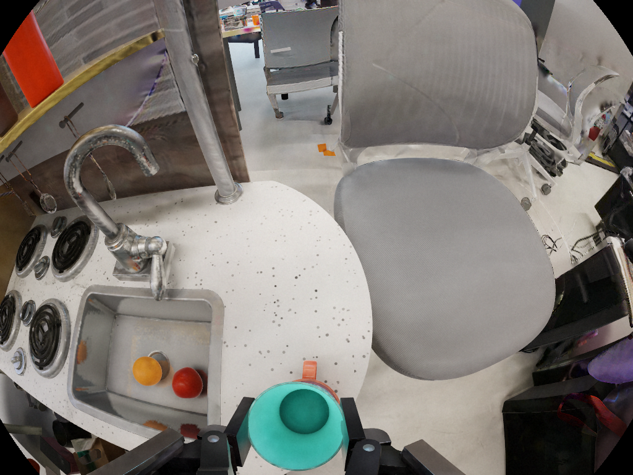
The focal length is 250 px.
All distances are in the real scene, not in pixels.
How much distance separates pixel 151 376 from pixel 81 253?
23.8 centimetres

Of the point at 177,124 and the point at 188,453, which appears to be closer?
the point at 188,453

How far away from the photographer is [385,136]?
1.581 feet

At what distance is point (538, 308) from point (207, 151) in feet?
1.984

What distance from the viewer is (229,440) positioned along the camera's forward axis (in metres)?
0.078

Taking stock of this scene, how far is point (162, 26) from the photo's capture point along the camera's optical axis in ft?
0.452

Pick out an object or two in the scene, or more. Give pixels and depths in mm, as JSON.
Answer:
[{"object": "chair", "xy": [496, 270], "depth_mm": 372}, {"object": "red toy tomato", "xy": [191, 385], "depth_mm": 239}, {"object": "orange fruit", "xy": [146, 375], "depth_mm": 234}, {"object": "faucet handle", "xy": [157, 273], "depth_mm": 242}, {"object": "teal cup", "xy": [298, 423], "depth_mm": 145}]

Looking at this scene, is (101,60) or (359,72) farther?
(359,72)

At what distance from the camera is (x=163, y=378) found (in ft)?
0.866

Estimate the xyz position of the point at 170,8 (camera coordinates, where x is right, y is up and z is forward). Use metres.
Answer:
(-0.126, 0.197, 0.125)

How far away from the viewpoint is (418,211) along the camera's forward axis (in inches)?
17.50

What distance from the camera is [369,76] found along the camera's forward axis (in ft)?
1.088

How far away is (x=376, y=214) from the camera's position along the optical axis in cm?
43.7

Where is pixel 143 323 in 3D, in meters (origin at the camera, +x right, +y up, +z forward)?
(-0.264, -0.131, 0.305)

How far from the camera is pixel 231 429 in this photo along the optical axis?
0.082 m

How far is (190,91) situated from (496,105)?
559mm

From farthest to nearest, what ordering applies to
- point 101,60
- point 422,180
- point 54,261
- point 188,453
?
point 422,180, point 54,261, point 101,60, point 188,453

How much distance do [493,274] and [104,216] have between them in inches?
22.59
